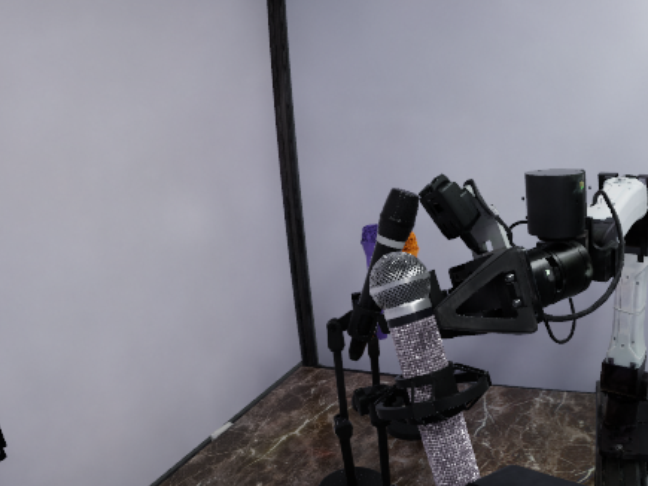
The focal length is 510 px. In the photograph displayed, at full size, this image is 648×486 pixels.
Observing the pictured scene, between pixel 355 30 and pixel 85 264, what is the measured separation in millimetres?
749

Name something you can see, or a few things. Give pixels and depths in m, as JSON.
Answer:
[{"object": "glittery pink microphone", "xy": [411, 330], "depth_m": 0.384}]

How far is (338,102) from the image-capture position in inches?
44.64

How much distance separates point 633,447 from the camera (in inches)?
26.98

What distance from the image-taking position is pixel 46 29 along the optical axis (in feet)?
2.104

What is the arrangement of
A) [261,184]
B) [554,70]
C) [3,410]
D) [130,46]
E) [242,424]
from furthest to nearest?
[261,184] > [242,424] > [554,70] > [130,46] > [3,410]

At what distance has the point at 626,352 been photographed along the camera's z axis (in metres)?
0.698

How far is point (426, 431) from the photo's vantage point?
0.378m

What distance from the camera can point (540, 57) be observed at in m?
0.900

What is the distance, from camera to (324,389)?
43.30 inches

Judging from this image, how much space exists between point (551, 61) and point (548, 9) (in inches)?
4.31

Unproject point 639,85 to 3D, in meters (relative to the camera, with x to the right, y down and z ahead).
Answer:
(0.592, -0.322, 0.813)

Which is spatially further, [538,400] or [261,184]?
[261,184]

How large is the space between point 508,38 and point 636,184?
0.466 meters

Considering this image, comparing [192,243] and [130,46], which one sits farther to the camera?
[192,243]

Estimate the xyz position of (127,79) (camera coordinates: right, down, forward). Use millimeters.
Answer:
(-334, -281, 793)

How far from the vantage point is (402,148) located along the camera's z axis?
1.084 m

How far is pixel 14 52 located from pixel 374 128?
2.454 ft
